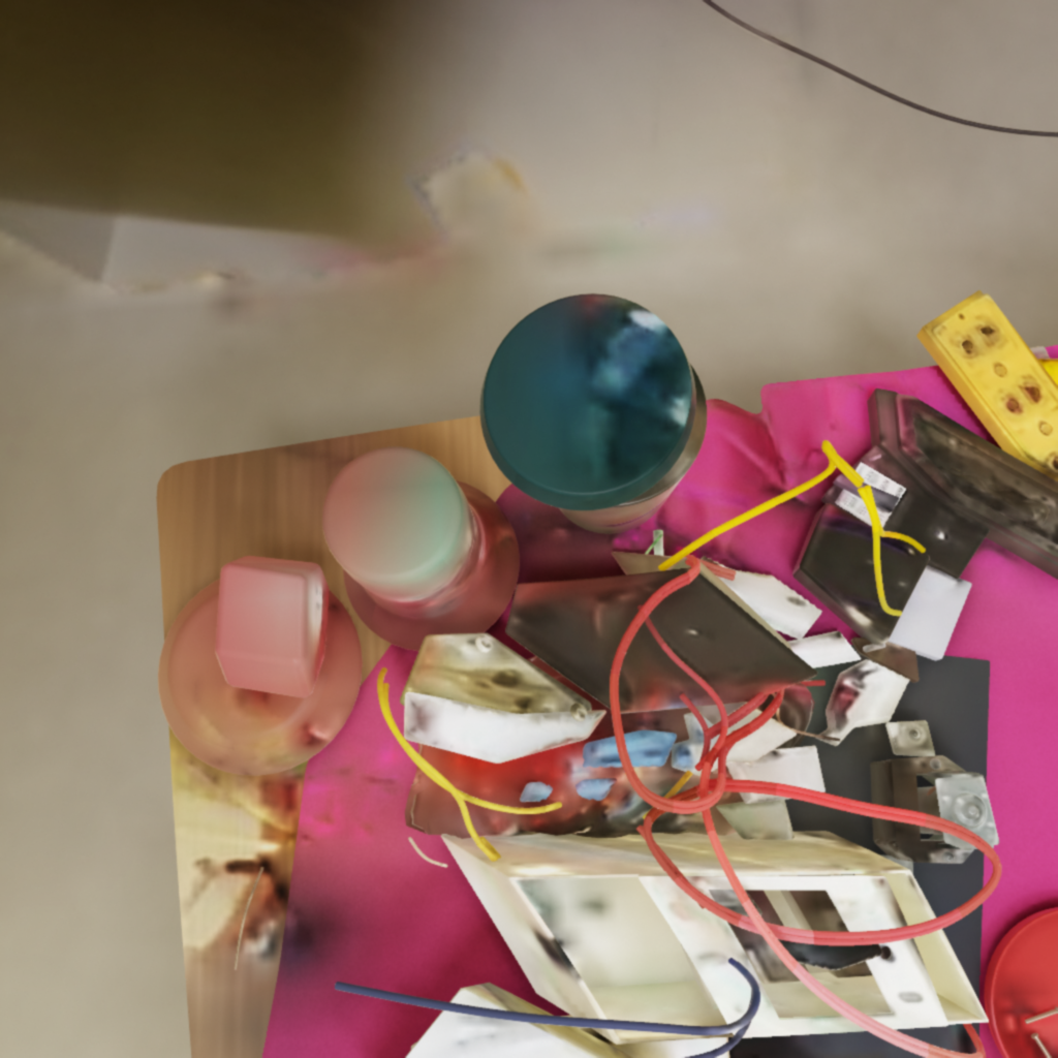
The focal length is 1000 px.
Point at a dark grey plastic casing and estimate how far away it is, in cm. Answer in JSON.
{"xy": [909, 432], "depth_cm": 60.8}
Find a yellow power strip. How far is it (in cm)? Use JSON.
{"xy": [975, 367], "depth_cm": 61.0}
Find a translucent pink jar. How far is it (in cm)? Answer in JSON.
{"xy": [458, 564], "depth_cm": 53.6}
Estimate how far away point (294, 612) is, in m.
0.547
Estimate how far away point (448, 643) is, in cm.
56.4
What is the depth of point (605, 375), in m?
0.520
